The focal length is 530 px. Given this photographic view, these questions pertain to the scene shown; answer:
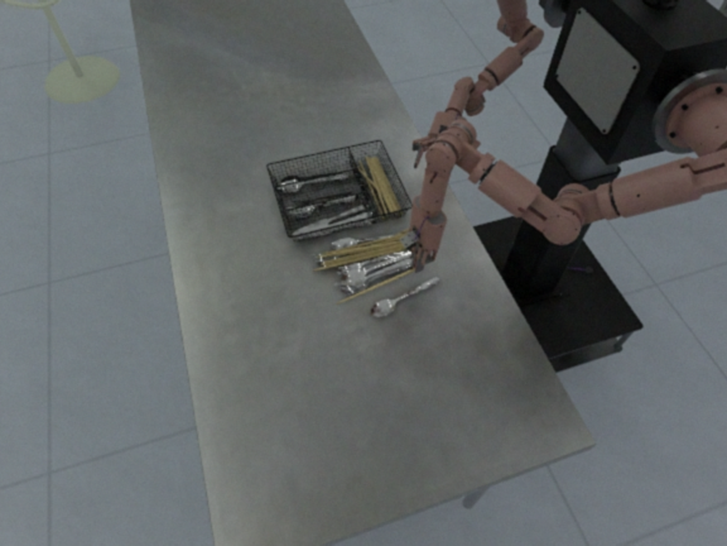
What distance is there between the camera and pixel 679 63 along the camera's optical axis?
0.974 meters

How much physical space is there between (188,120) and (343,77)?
19.84 inches

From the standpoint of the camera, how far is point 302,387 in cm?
112.2

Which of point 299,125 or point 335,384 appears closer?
point 335,384

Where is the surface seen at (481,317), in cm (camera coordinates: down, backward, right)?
(10.3, -121.6, 27.0)

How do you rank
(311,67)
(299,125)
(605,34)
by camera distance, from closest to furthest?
(605,34) < (299,125) < (311,67)

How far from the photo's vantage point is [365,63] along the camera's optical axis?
1.754 m

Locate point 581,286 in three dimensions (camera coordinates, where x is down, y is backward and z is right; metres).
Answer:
(0.046, -1.838, 0.756)

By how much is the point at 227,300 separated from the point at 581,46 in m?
0.965

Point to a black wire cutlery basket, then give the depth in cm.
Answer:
(356, 172), 142.2 cm

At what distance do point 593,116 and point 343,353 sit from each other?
75.3 cm

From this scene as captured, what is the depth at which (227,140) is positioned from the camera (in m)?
1.543

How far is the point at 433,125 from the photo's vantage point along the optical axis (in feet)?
4.690

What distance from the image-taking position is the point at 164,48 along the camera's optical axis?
1796mm

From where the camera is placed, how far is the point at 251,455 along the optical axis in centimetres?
104.3

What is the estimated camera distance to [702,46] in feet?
3.133

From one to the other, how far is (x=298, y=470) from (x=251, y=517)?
115 millimetres

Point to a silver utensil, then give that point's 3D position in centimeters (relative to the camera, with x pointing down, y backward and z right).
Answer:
(360, 276), at (0.8, -126.5, -0.7)

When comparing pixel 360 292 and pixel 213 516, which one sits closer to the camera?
pixel 213 516
